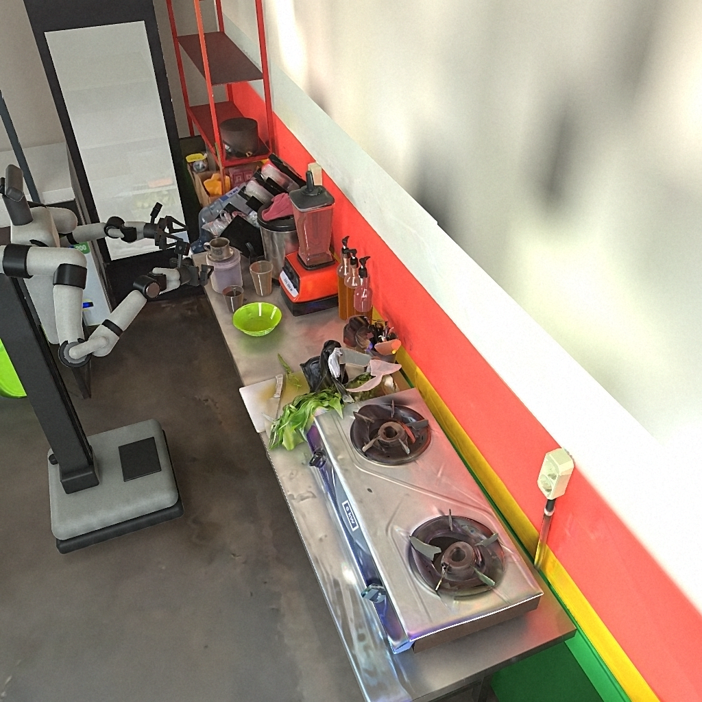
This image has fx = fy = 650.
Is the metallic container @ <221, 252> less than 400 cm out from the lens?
yes
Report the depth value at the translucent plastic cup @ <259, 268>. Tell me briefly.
In this image, the depth of the translucent plastic cup @ <259, 268> is roughly 255 cm.
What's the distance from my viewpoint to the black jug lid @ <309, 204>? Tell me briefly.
Looking through the camera, the black jug lid @ <309, 204> is about 223 cm away.
